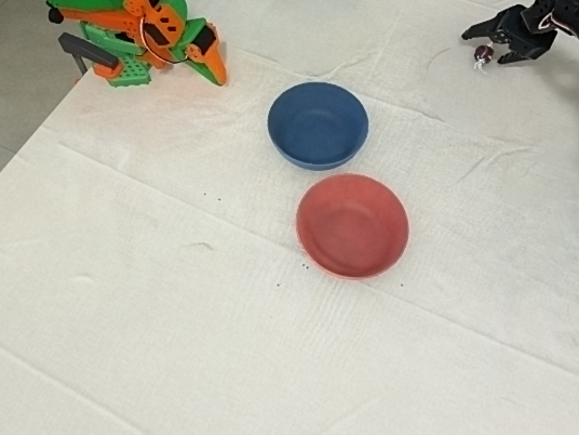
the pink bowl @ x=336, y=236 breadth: 0.13 metres.
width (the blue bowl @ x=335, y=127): 0.13 metres.
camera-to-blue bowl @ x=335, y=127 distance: 0.70 metres.
